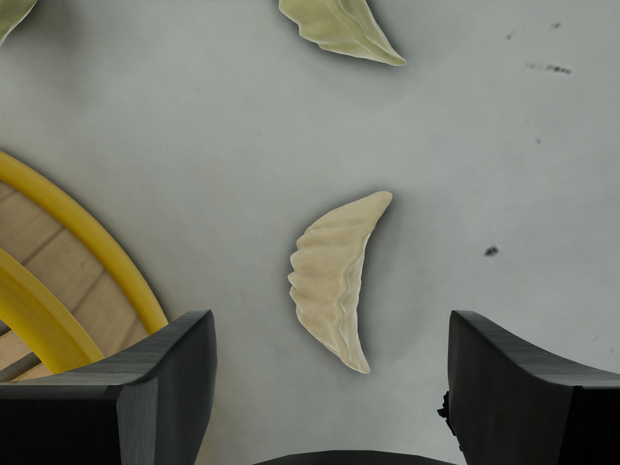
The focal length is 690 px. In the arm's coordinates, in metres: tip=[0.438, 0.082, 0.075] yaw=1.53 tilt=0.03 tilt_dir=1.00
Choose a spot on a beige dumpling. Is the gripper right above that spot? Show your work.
Beige dumpling: at (321, 267)
Where the gripper would land: (320, 280)
Offset right in the image ≈ 0.000 m
Offset up in the image ≈ 0.004 m
Image right, in the arm's axes = (cos(yaw), sin(yaw)) = (cos(1.53), sin(1.53)) = (0.041, 0.999)
Image up, in the arm's axes = (-sin(yaw), cos(yaw)) = (-0.999, 0.041)
Move = offset right × image right + offset up × image up = 0.000 × (0.041, 0.999) + 0.004 × (-0.999, 0.041) = (-0.004, 0.000) m
New position = tip + move = (0.438, 0.082) + (-0.004, 0.000) = (0.434, 0.082) m
Distance to move = √((-0.004)² + 0.000²) = 0.004 m
Lined up (within 0.02 m)? 0.004 < 0.02, so yes
